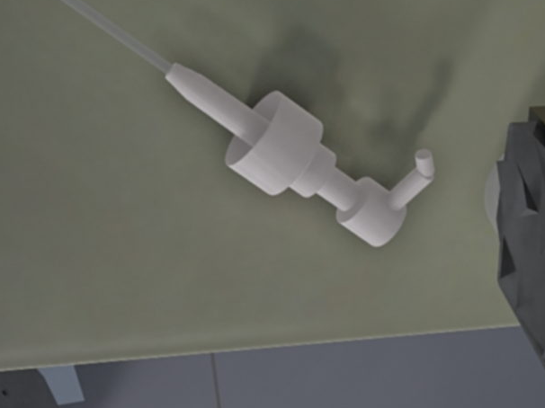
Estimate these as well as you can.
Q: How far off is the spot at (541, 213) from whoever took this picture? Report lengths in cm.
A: 6.5
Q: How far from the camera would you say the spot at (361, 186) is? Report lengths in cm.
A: 25.7
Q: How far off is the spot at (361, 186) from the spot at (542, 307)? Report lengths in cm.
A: 19.1
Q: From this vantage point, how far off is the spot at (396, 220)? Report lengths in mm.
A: 255
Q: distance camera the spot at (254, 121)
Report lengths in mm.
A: 242
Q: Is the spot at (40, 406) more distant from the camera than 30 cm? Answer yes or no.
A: yes
